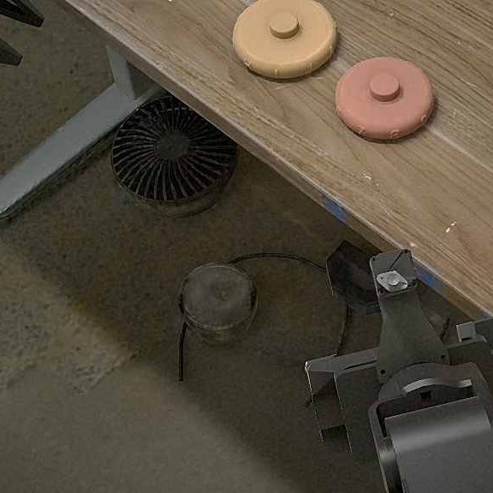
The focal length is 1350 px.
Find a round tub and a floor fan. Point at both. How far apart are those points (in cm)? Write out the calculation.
Round tub: at (217, 310), depth ≈ 199.9 cm
Floor fan: at (148, 144), depth ≈ 216.3 cm
Offset in the image plane ≈ 28.7 cm
Depth offset = 216.3 - 199.9 = 16.4 cm
Straight-line distance = √(offset in the image plane² + depth offset²) = √(28.7² + 16.4²) = 33.1 cm
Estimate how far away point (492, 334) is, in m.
0.898
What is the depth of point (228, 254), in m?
2.137
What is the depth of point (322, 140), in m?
1.154
